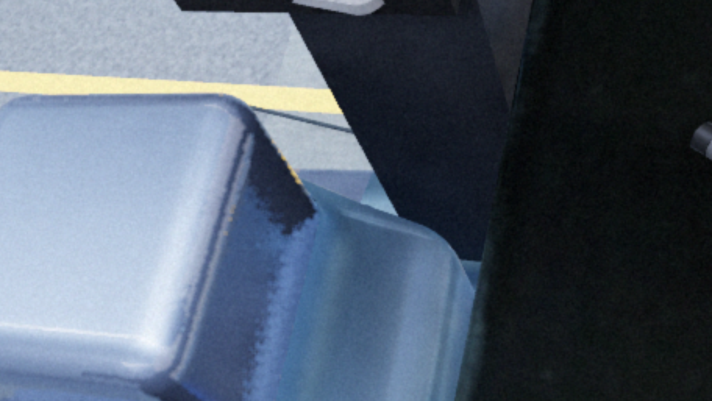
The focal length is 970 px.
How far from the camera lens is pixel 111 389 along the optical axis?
55.5 cm

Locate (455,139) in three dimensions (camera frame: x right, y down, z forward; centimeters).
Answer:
(7.9, -4.8, 77.3)

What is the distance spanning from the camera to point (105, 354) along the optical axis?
54.9 cm

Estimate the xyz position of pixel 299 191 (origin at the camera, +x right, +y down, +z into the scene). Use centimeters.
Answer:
(-4.1, -0.7, 69.5)

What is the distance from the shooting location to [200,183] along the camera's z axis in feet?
1.94

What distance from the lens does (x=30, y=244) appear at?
0.60 meters

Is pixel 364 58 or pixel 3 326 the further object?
pixel 364 58

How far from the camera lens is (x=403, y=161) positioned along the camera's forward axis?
0.83 meters

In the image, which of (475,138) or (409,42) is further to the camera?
(475,138)

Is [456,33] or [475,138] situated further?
[475,138]

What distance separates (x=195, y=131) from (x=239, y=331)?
129mm

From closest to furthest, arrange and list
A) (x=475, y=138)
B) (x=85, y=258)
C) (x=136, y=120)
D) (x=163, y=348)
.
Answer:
(x=163, y=348) → (x=85, y=258) → (x=136, y=120) → (x=475, y=138)

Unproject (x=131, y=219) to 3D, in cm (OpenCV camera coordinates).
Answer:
(-13.6, 1.1, 58.8)

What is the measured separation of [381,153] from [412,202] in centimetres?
8.3

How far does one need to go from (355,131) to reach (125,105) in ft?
0.73

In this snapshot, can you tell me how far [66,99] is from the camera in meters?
0.66

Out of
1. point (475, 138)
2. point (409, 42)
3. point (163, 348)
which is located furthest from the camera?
point (475, 138)

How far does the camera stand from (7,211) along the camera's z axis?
0.62 m

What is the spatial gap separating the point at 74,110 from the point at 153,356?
0.20 metres

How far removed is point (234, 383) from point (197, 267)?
0.09m

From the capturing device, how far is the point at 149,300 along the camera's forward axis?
1.825 feet

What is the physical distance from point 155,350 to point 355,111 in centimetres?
29.9

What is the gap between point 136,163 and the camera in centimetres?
61.0
